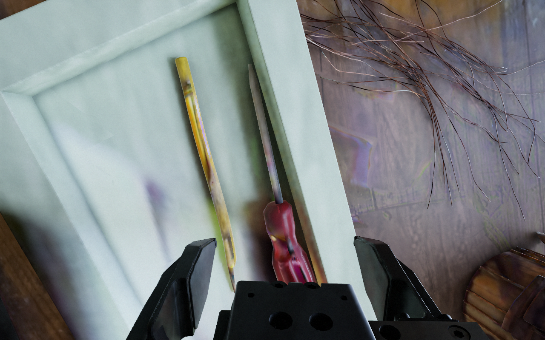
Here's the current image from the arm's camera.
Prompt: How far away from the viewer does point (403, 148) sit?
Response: 11.9 inches.

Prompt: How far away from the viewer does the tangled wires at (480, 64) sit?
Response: 11.8 inches.

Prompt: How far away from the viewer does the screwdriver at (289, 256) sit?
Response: 8.5 inches.

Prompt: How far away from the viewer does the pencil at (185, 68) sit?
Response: 7.8 inches.

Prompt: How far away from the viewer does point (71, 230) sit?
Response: 6.9 inches.

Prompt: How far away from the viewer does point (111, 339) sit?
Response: 7.4 inches.

